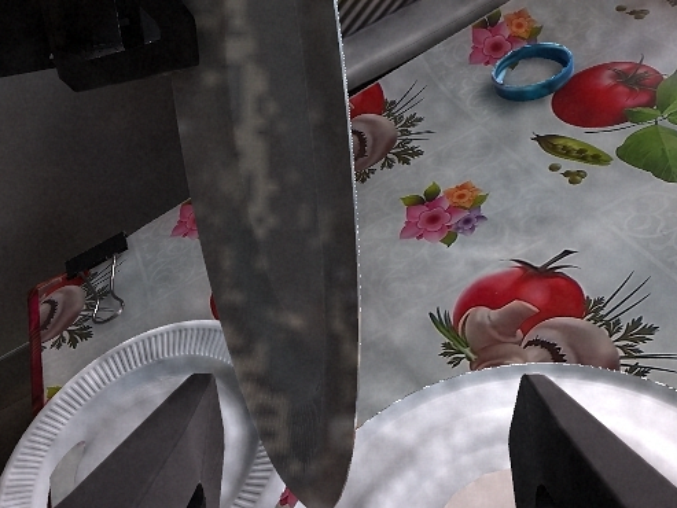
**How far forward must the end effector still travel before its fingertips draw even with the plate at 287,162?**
7.2 cm

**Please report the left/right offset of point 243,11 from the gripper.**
Left 2.8 cm

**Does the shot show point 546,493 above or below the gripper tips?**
Below

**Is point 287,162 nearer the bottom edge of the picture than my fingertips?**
No

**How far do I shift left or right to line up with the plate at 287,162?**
Left 1.6 cm

